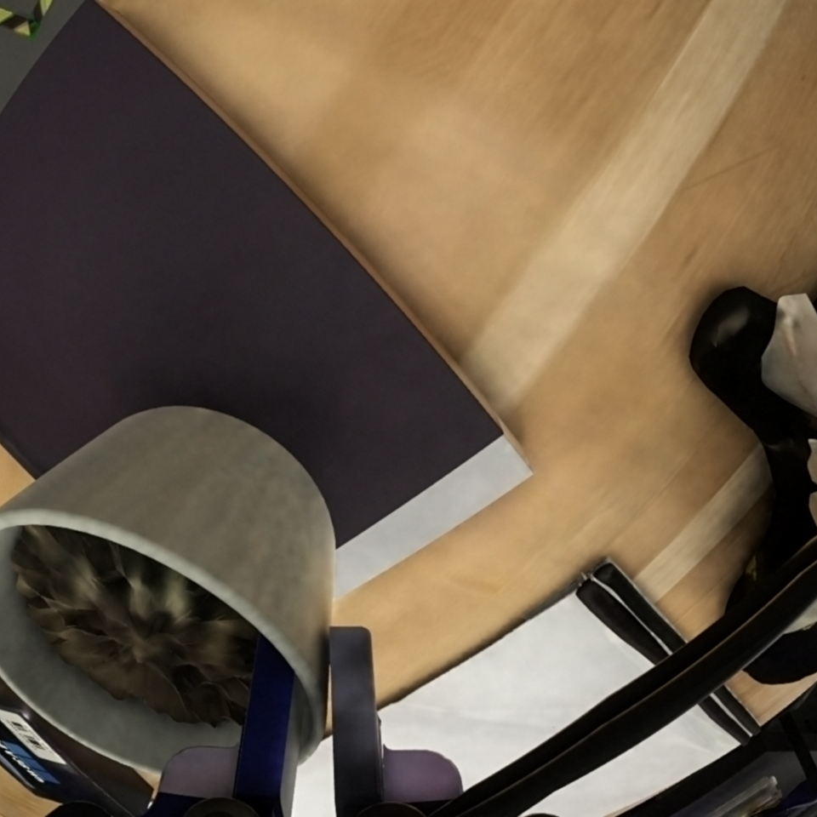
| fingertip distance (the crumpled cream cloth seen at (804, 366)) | 17cm |
